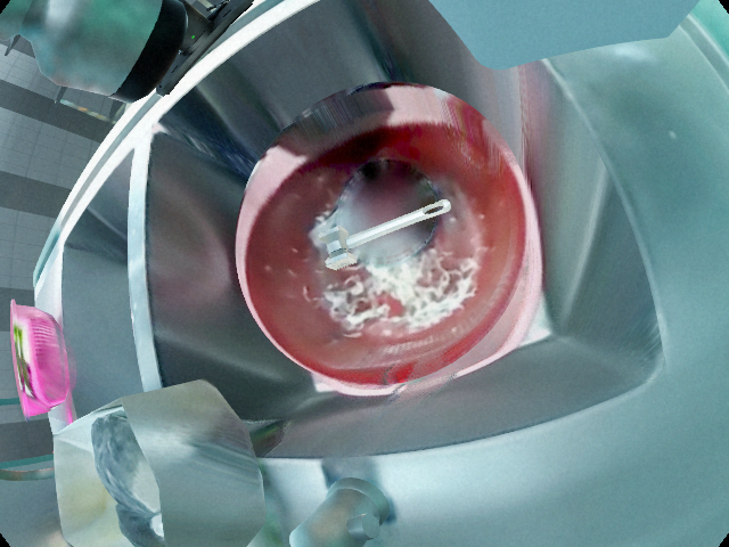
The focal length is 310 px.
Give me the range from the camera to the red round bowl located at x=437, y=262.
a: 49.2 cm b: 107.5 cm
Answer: a
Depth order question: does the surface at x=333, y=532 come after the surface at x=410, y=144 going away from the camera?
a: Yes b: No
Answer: b
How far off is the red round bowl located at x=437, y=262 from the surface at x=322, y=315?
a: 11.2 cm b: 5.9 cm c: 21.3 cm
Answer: c
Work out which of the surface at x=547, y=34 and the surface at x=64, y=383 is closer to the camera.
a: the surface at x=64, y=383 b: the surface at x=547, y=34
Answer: b
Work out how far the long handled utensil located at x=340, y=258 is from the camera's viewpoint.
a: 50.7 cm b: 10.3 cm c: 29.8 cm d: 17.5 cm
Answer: a
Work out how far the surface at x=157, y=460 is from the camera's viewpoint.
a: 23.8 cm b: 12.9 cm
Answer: b
